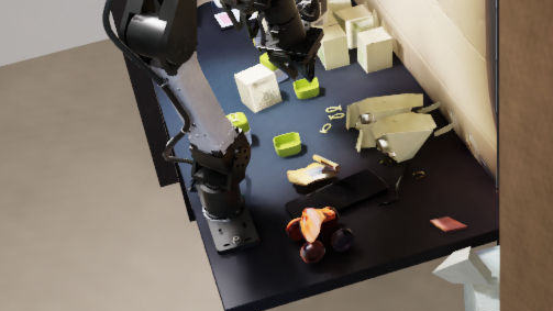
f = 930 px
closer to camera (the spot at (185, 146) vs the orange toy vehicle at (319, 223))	orange toy vehicle at (319, 223)
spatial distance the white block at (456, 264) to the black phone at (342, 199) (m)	0.25
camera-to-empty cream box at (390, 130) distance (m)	1.57
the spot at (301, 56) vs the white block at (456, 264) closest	white block at (456, 264)
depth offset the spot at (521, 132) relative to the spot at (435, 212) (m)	-0.45
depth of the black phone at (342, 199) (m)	1.52
